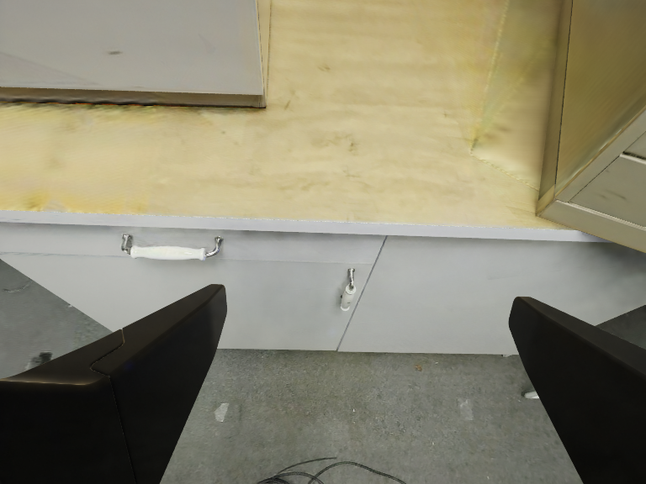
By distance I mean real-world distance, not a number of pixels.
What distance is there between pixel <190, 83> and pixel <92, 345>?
48.1cm

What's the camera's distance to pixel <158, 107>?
54.1cm

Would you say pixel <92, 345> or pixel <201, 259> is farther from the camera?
pixel <201, 259>

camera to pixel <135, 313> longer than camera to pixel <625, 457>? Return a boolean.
true

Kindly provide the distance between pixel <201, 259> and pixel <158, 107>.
22.8cm

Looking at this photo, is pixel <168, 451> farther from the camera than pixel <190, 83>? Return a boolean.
false

